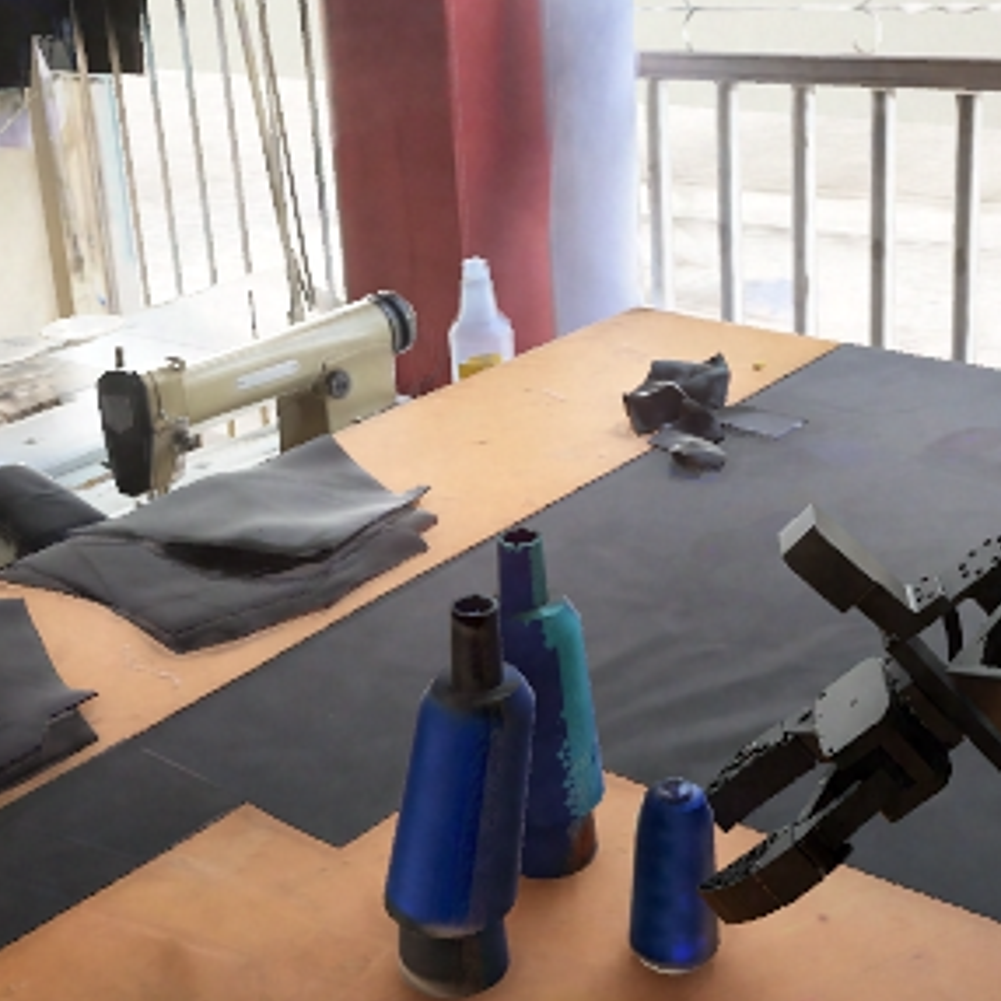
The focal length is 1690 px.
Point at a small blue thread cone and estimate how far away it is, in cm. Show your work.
Pixel: (684, 831)
Edge pixels: (673, 777), (673, 973)
Span in pixels = 973 - 777 = 196 px
Physical span ≈ 11.3 cm
Distance = focal length * physical span / span in pixels = 1690 * 11.3 / 196 = 97.4 cm
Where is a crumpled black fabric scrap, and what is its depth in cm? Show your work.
Pixel: (663, 386)
Edge pixels: (623, 409), (727, 368)
Span in pixels = sqrt((727 - 623)^2 + (409 - 368)^2) = 112 px
Physical span ≈ 13.0 cm
Distance = focal length * physical span / span in pixels = 1690 * 13.0 / 112 = 196.2 cm
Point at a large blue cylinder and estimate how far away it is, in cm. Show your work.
Pixel: (456, 764)
Edge pixels: (438, 996), (483, 595)
Span in pixels = sqrt((483 - 438)^2 + (996 - 595)^2) = 404 px
Physical span ≈ 24.3 cm
Distance = focal length * physical span / span in pixels = 1690 * 24.3 / 404 = 101.7 cm
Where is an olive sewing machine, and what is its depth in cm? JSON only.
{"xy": [148, 428], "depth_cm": 193.8}
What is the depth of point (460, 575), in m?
1.54
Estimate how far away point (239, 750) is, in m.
1.28
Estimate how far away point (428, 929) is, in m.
0.98
